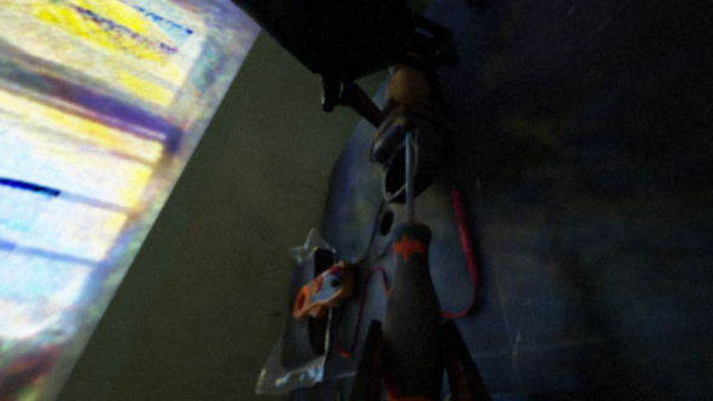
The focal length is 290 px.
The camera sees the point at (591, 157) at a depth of 15.6 cm.
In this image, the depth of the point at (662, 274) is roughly 11.1 cm.
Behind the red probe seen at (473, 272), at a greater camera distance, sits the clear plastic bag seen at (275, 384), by 30.6 cm.
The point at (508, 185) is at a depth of 21.3 cm.
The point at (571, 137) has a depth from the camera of 17.1 cm.
